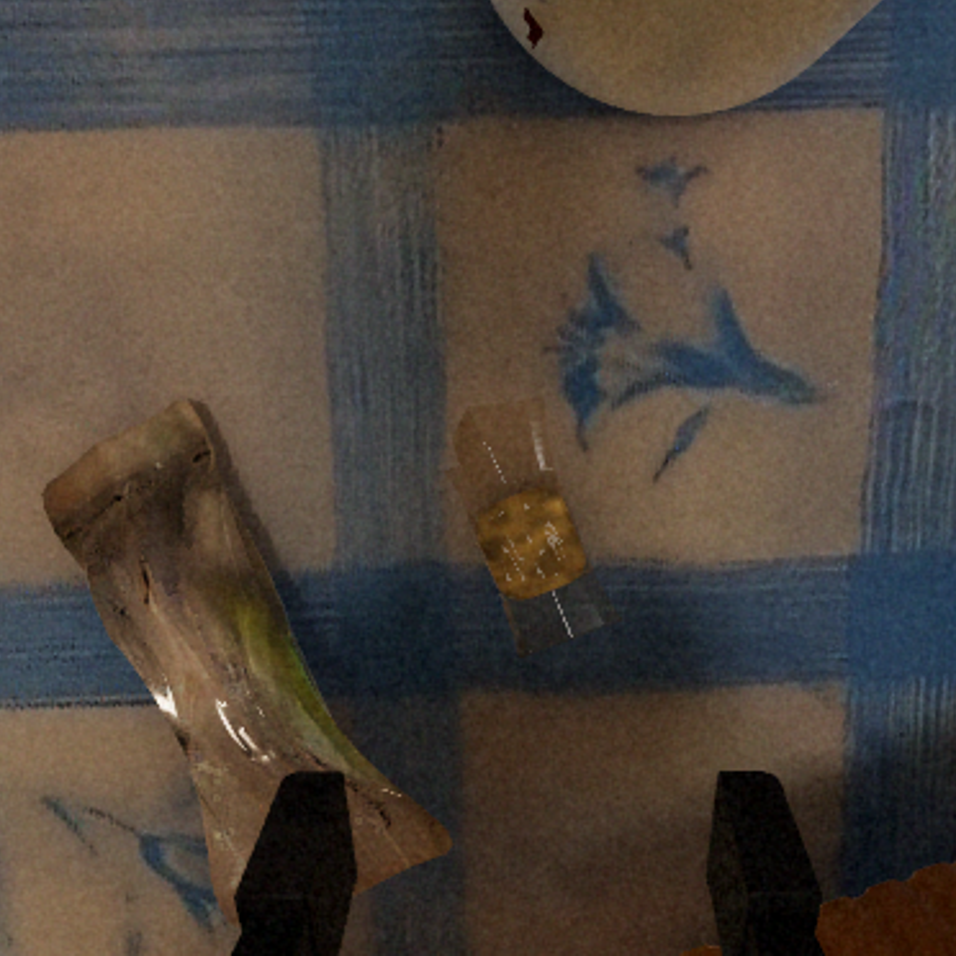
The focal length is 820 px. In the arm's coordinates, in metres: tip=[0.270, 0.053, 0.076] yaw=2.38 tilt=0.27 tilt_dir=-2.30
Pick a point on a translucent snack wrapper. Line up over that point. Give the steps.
Translucent snack wrapper: pixel (173, 607)
Going straight down, the gripper lands at: (539, 632)
Gap right in the image ≈ -0.069 m
Gap up in the image ≈ 0.009 m
Image right, in the arm's axes = (cos(yaw), sin(yaw)) = (cos(2.38), sin(2.38)) = (-0.724, 0.690)
Image up, in the arm's axes = (-sin(yaw), cos(yaw)) = (-0.690, -0.724)
Move = gap right × image right + gap up × image up = -0.069 × (-0.724, 0.690) + 0.009 × (-0.690, -0.724) = (0.044, -0.054) m
Goal = tip + move = (0.270, 0.053) + (0.044, -0.054) = (0.314, -0.001) m
Length of the move = √(0.044² + (-0.054)²) = 0.070 m
Already lined up (within 0.02 m)? 0.070 ≥ 0.02, so no
